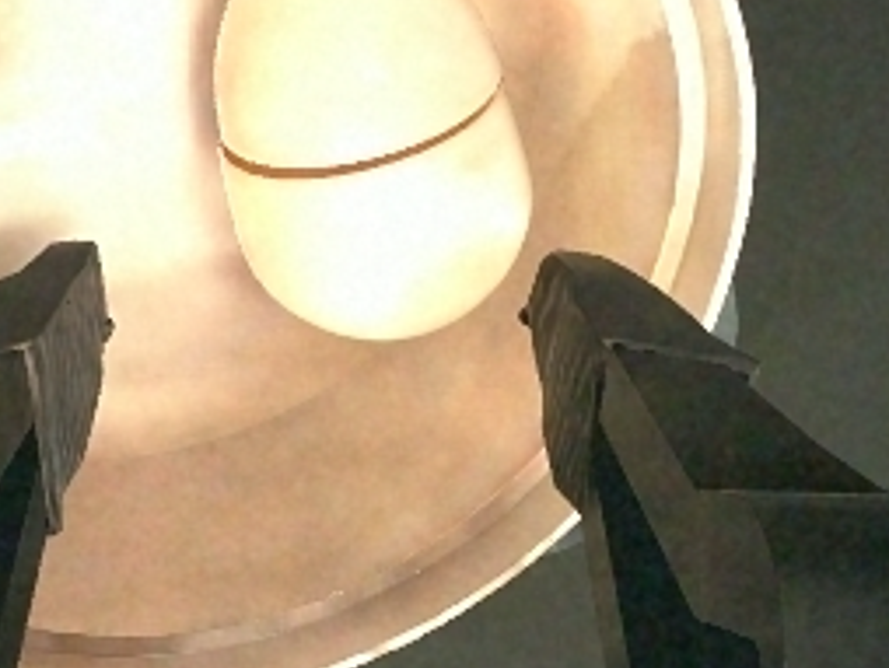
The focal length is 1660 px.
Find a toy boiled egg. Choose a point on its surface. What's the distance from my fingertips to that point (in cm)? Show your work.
Where the fingertips would meet: pixel (316, 283), depth ≈ 18.7 cm
Toy boiled egg: pixel (439, 239), depth ≈ 19.7 cm
Ahead = object depth − fingertip depth = 19.7 − 18.7 = 1.0 cm
Right of the fingertips ≈ 1.4 cm
Down from the fingertips ≈ -0.5 cm
Total distance = √(ahead² + right² + down²) = √(1.0² + 1.4² + (-0.5)²) = 1.8 cm
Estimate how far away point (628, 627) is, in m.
0.153
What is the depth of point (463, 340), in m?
0.227
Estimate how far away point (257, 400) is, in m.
0.238
